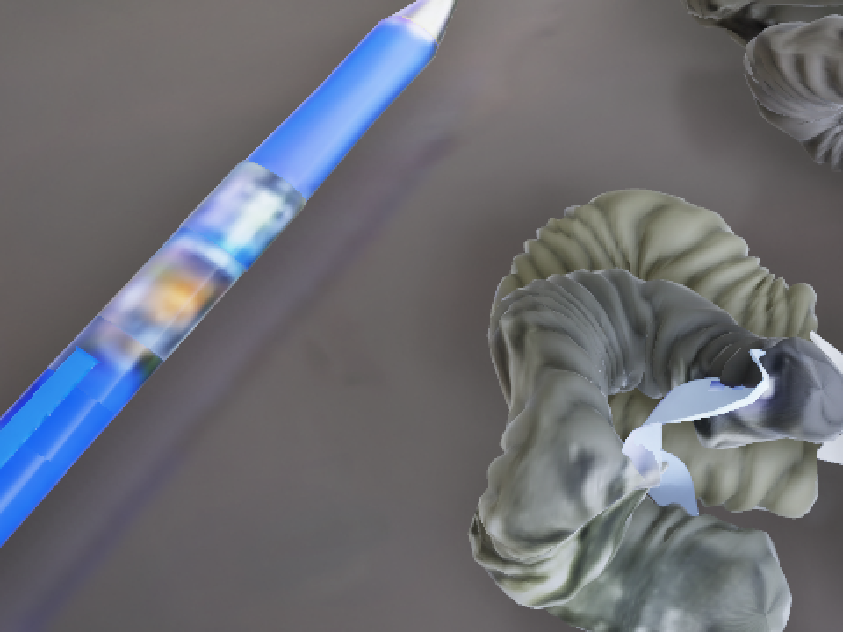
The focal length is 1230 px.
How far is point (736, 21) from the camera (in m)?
0.229
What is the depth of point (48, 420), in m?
0.192
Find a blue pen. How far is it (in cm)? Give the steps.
Pixel: (213, 265)
Endpoints: (160, 248), (217, 300)
Apparent size = sqrt((217 - 160)^2 + (300 - 248)^2) = 77 px
Actual size ≈ 1.3 cm
Depth = focal length * actual size / apparent size = 1230 * 1.3 / 77 = 20.8 cm
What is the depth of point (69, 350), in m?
0.200
